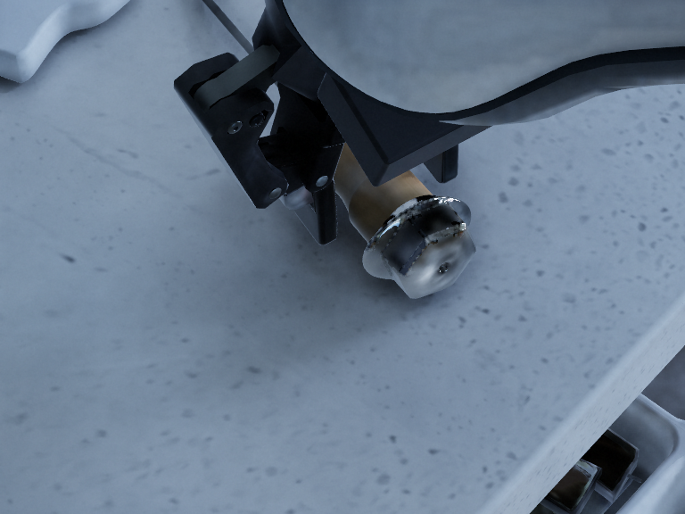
Comparing the spot at (474, 117) and the spot at (86, 41), the more distant object is the spot at (86, 41).
Between the spot at (567, 244) and the spot at (375, 52), the one more in the foreground is the spot at (375, 52).
The picture puts the spot at (508, 13) at a depth of 62.8 cm.
Looking through the camera, the spot at (401, 366) is about 94.4 cm away.
A string stretched from the spot at (508, 13) to the spot at (86, 41) would measure 42.5 cm.
The range from the camera to the spot at (328, 315) is 95.6 cm.
The distance from the spot at (328, 315) to the spot at (401, 366) is 3.4 cm.
